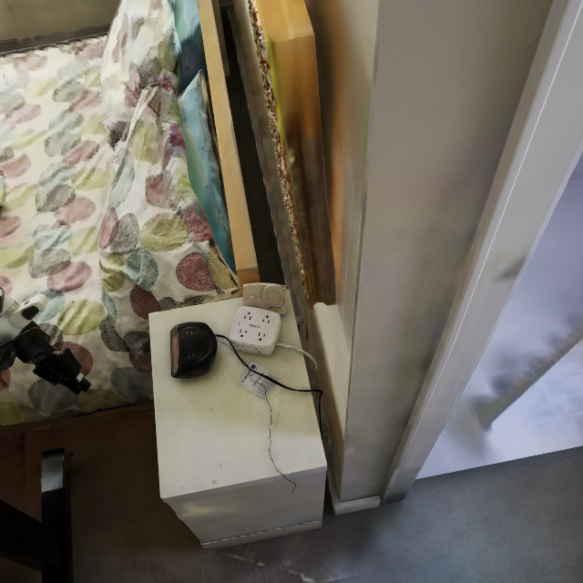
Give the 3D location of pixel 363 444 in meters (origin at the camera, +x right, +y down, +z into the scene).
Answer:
(0.165, 0.347, 1.365)

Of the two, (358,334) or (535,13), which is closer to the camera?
(535,13)

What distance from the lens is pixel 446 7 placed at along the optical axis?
0.469 meters

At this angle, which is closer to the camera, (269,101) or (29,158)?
(269,101)

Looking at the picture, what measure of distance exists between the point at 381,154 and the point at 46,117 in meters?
1.976

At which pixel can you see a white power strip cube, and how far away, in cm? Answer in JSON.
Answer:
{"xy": [251, 323], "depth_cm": 141.9}

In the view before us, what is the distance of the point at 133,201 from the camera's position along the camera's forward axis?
171.5 cm

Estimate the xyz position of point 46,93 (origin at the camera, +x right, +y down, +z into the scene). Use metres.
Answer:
(-0.934, -0.757, 2.294)

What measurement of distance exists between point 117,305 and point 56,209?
1.647 feet

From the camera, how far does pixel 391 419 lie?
1258 millimetres

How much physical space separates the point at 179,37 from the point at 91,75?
1.389 feet

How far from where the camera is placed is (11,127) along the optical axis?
7.219 feet

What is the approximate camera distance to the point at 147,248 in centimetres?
163.0

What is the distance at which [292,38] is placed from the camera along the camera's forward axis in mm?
565

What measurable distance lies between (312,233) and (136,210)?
3.235 feet

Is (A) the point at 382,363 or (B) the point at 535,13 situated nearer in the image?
(B) the point at 535,13

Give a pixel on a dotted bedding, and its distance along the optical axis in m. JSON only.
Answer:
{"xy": [149, 212], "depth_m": 1.663}

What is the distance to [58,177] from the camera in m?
2.078

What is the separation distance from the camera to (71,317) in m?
1.788
